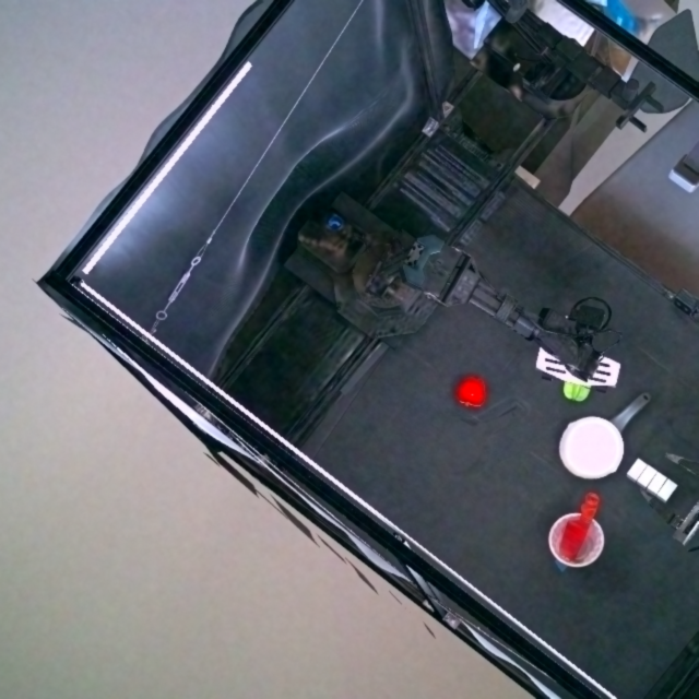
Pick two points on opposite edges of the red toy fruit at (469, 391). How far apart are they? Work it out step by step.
Real size ≈ 5.1 cm
Opposite edges: (457, 391), (484, 391)
Size in pixels = 484 - 457 = 27 px
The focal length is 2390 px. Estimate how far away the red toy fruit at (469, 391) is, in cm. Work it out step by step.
Depth = focal length * real size / size in pixels = 2390 * 5.1 / 27 = 451.4 cm
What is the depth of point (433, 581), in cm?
321.5
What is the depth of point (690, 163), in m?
3.311
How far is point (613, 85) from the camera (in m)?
4.320
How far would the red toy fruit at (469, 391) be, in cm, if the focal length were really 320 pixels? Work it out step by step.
Depth = focal length * real size / size in pixels = 320 * 5.1 / 27 = 60.4 cm
